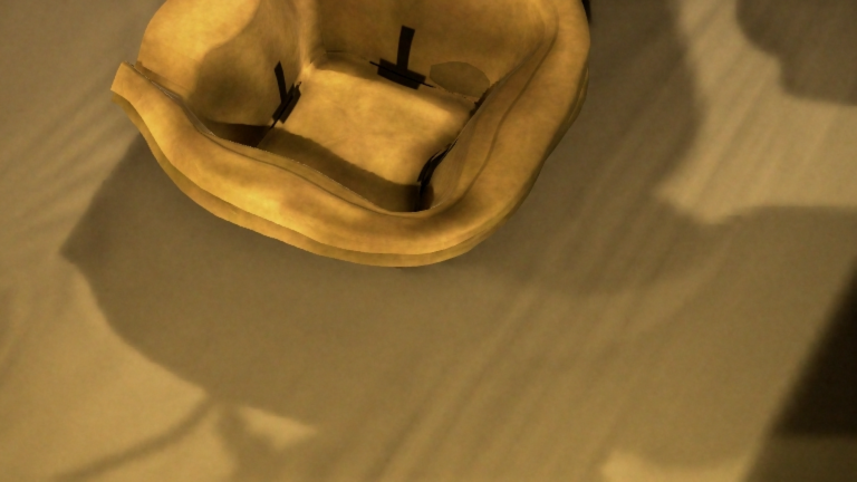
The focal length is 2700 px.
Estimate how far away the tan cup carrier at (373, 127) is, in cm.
70.1
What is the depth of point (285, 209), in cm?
68.3
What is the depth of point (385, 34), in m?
0.75
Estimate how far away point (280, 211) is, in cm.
68.3
